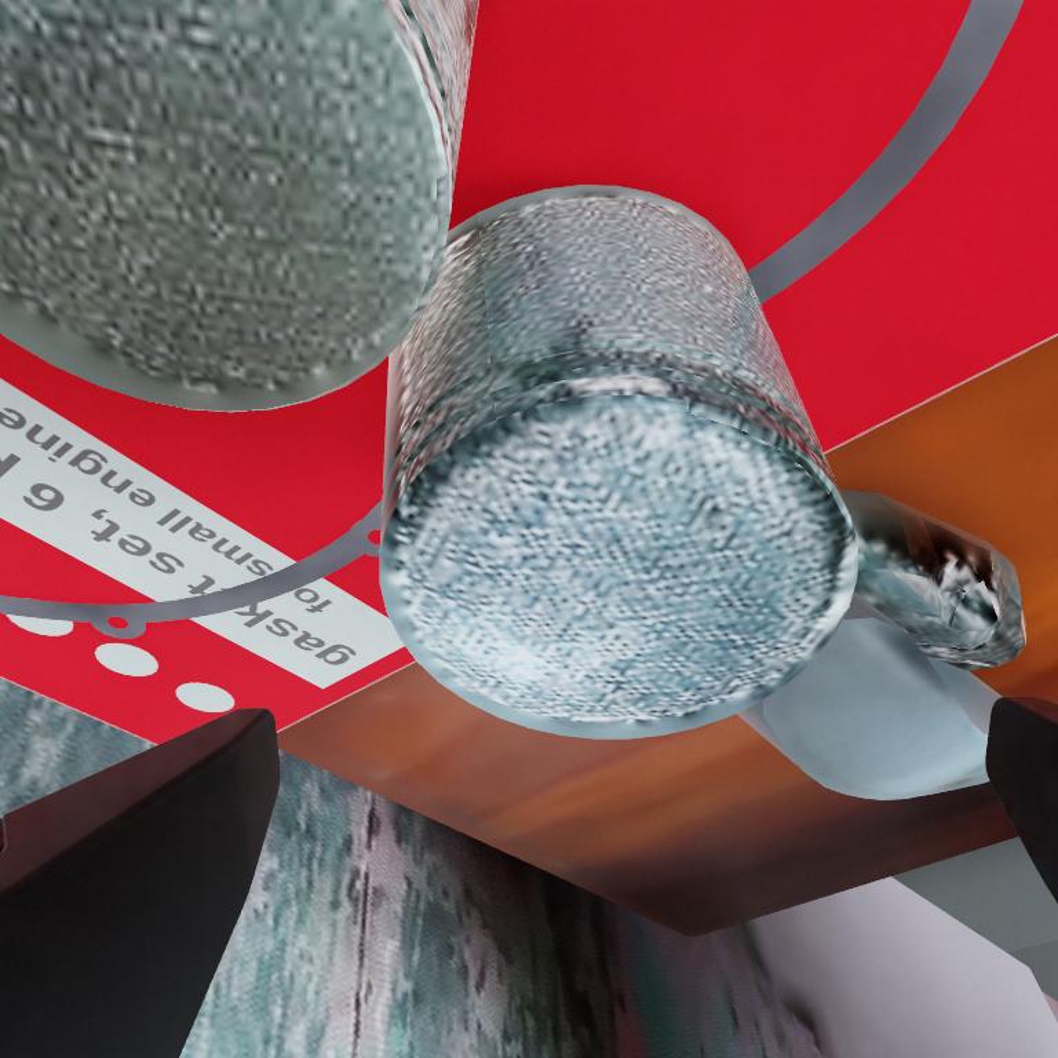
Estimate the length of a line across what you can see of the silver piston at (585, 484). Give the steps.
Physical size ≈ 8.5 cm
Opposite edges: (471, 217), (689, 729)
Size in pixels = √((689 - 471)² + (729 - 217)²) = 556 px
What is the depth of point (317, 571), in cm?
20.2
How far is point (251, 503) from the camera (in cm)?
18.7
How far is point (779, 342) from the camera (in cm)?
16.1
